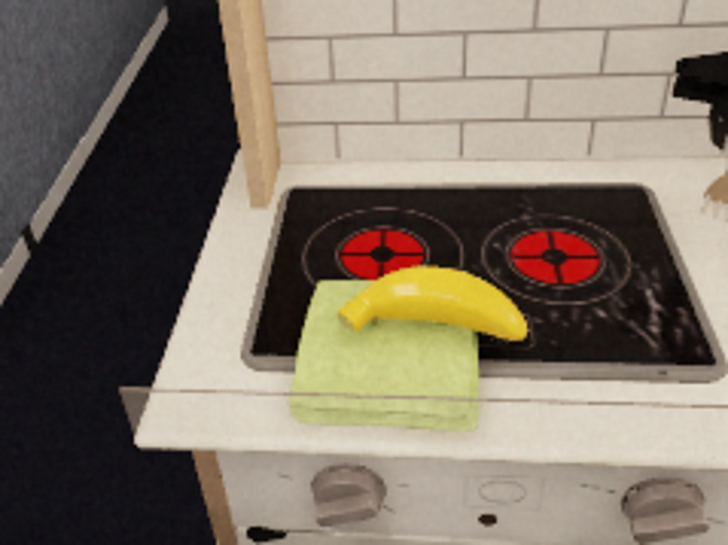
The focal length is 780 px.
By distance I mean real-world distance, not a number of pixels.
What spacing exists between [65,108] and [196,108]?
1.171ft

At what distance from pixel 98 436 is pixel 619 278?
829 millimetres

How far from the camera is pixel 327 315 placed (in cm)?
49.3

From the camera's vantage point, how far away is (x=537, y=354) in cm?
47.6

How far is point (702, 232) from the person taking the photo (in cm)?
57.0

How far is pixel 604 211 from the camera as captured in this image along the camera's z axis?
585 mm

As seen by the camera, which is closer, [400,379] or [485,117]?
[400,379]

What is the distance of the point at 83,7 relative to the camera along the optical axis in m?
1.70

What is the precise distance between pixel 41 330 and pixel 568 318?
1.03 metres

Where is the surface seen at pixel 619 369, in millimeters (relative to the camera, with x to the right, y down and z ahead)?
(146, 55, 465)

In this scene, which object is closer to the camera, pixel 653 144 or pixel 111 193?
pixel 653 144

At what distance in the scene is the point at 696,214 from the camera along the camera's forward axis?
58.6 centimetres

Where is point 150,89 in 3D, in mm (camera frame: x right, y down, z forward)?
(-556, -476, 1968)

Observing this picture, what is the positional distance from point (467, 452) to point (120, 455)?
0.77 metres

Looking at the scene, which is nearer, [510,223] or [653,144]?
[510,223]

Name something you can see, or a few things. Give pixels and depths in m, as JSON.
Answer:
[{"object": "yellow banana", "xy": [440, 290], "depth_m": 0.463}, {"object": "oven knob", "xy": [367, 494], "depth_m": 0.457}]

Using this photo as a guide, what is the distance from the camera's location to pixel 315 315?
19.43 inches

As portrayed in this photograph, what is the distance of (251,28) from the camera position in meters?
0.54
